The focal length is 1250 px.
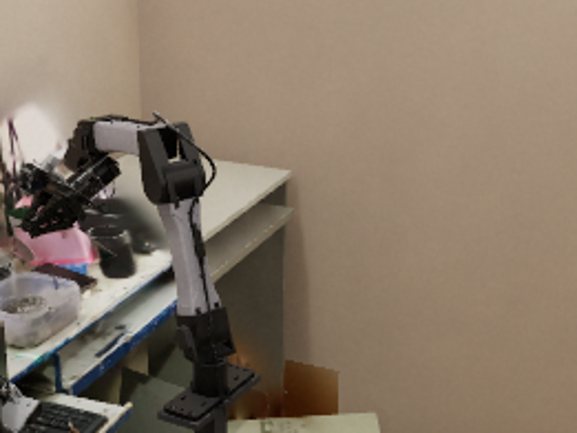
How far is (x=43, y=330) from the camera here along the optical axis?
2.359 metres

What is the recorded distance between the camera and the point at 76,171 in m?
2.350

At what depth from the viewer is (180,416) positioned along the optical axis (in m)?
2.090

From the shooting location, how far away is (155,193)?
2.091 meters

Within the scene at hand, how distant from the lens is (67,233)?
9.116ft

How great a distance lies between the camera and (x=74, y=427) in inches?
87.11

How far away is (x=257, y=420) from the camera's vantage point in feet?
10.474
